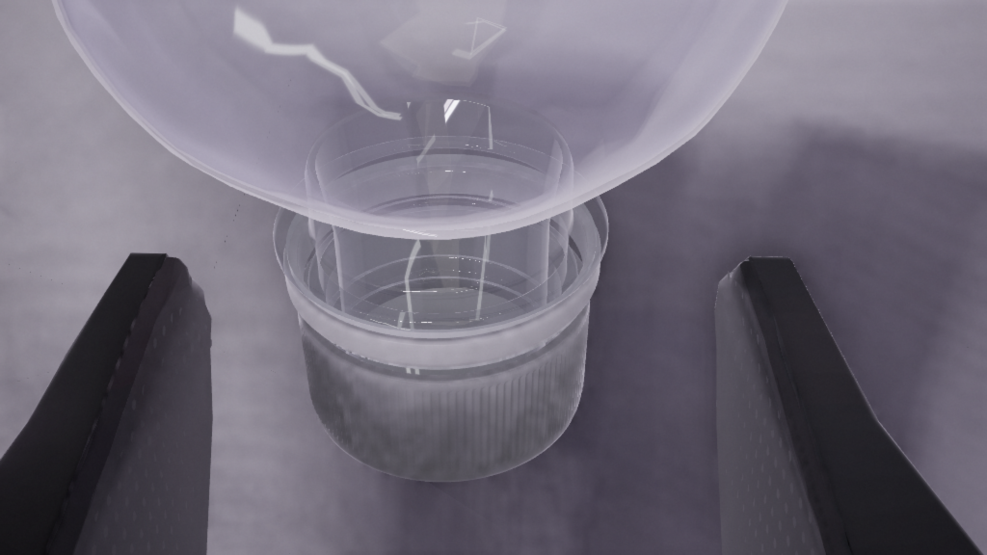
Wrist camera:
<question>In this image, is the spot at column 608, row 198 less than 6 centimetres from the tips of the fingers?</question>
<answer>yes</answer>
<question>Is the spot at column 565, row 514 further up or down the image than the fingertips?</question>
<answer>down</answer>
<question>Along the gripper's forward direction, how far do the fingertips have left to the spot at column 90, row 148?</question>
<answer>roughly 3.7 centimetres</answer>
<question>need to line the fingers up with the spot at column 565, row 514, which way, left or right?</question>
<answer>right</answer>
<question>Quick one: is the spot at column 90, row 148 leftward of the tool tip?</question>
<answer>yes</answer>
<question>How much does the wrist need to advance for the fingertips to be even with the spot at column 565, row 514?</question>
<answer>roughly 1.5 centimetres</answer>
